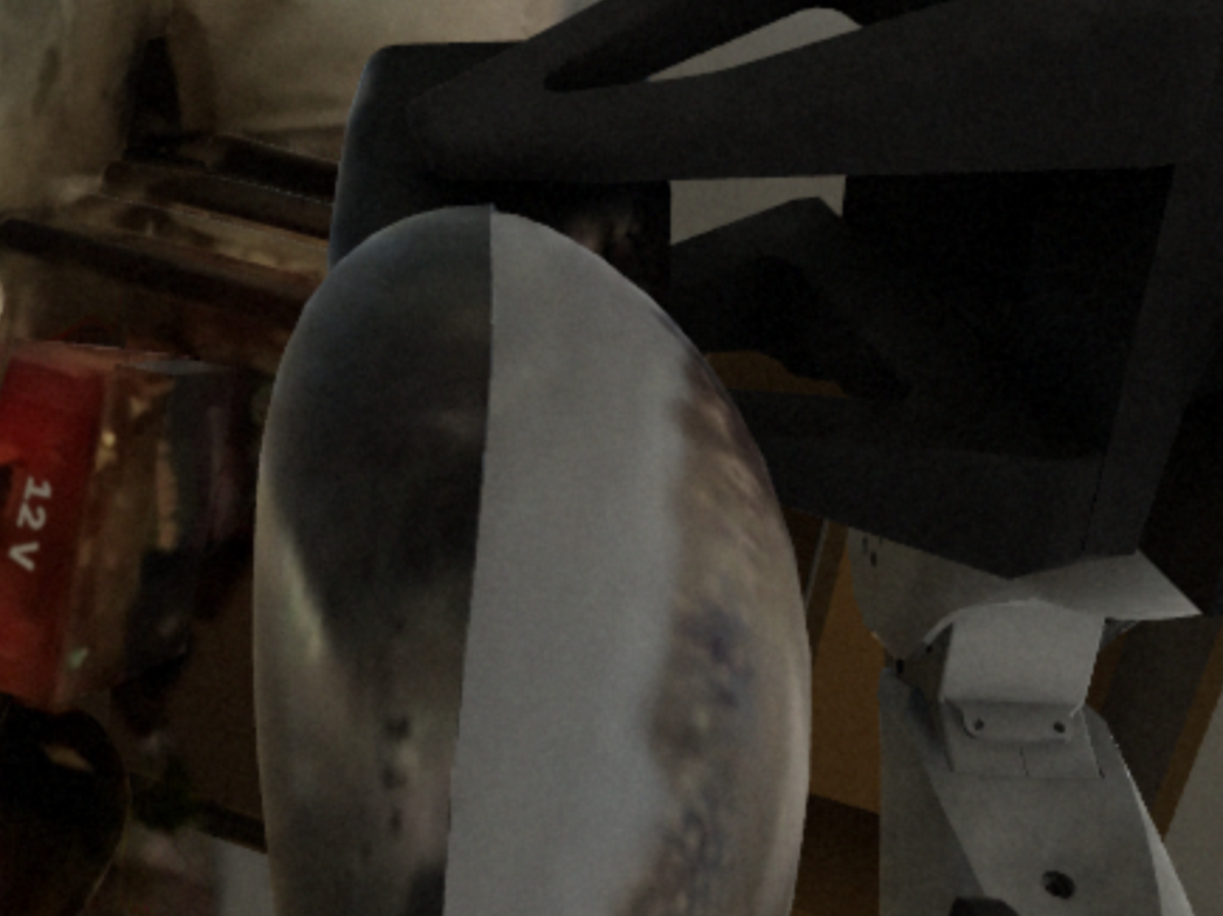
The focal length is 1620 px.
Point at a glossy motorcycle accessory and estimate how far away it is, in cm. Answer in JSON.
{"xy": [598, 872], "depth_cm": 9.2}
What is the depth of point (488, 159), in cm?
17.3
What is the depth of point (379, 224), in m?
0.17
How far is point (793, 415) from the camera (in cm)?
19.3
